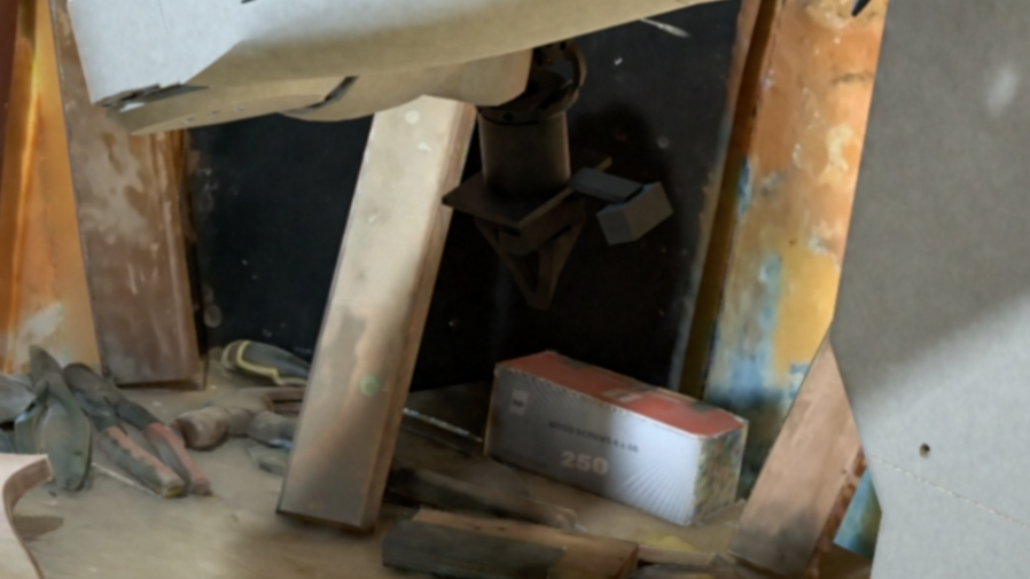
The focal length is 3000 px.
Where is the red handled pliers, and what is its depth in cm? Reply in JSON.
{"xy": [155, 475], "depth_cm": 206.5}
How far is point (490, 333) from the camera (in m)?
2.250
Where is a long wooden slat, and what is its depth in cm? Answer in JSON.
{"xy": [330, 438], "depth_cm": 205.4}
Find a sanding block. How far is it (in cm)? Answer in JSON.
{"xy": [512, 563], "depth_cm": 197.4}
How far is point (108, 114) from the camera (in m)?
1.524
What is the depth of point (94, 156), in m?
2.144
